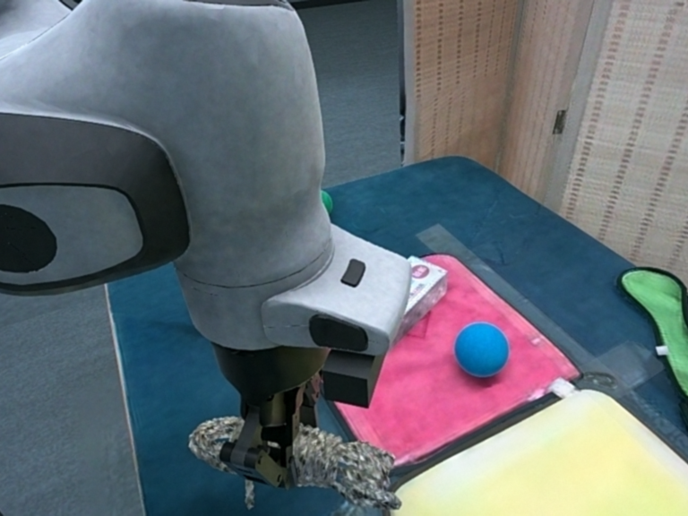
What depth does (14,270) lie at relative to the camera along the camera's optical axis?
21.2cm

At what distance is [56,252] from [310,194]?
10.9 centimetres

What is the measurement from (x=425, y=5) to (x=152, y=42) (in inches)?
34.10

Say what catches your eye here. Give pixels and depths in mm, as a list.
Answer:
- blue ball (482, 341): 557 mm

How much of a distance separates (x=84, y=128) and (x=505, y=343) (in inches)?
19.00

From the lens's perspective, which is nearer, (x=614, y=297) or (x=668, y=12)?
(x=614, y=297)

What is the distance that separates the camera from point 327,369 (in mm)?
270

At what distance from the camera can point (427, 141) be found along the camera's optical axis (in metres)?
1.100

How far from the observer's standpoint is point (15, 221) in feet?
0.653

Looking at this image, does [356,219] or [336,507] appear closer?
[336,507]

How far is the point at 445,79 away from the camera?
1.063 meters

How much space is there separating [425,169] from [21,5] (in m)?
0.814

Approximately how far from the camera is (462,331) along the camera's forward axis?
580 mm

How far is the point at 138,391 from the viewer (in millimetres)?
605

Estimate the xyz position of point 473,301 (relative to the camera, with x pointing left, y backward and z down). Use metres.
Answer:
(-0.178, -0.694, 0.059)

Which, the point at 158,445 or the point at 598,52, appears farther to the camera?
the point at 598,52

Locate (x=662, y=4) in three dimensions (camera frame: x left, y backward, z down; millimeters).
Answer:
(-474, -739, -378)

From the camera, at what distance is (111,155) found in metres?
0.197
